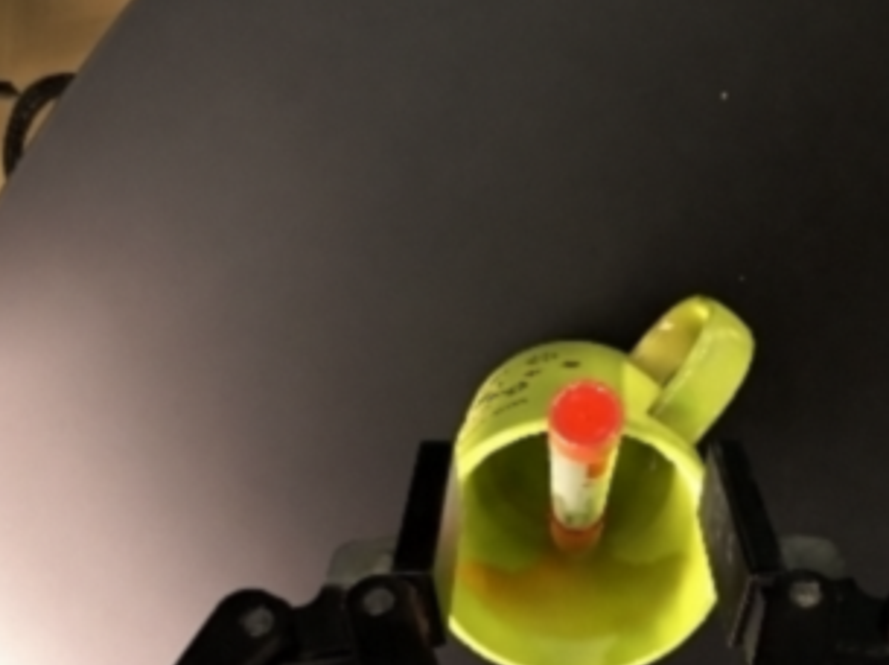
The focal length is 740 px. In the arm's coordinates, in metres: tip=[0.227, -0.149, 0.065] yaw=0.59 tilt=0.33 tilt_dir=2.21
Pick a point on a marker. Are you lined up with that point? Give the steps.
Marker: pixel (578, 508)
Spot straight below the gripper: (580, 458)
Gap right in the image: about 0.000 m
Gap up in the image: about -0.032 m
Image right, in the arm's axes = (cos(yaw), sin(yaw)) = (cos(0.59), sin(0.59)) = (0.831, 0.556)
Image up, in the arm's axes = (-sin(yaw), cos(yaw)) = (-0.556, 0.831)
Move = gap right * image right + gap up * image up = 0.000 * (0.831, 0.556) + (-0.032) * (-0.556, 0.831) = (0.018, -0.027) m
New position = tip + move = (0.227, -0.149) + (0.018, -0.027) = (0.245, -0.176) m
Distance to move = sqrt(0.018^2 + (-0.027)^2) = 0.032 m
Lined up (within 0.02 m)? 0.032 >= 0.02, so no
